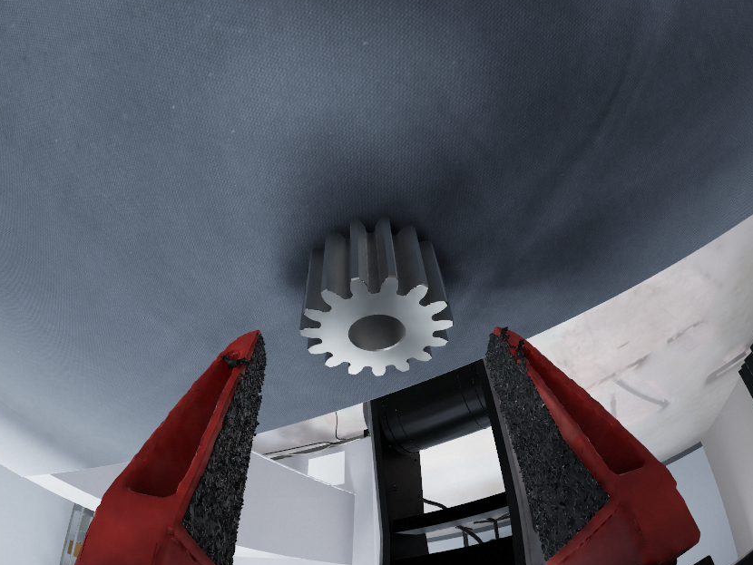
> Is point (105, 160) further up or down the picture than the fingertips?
up
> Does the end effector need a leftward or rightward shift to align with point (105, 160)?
left
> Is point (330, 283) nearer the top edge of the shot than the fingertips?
yes
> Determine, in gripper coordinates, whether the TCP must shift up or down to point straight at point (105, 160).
up
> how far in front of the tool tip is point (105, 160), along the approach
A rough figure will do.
0.02 m
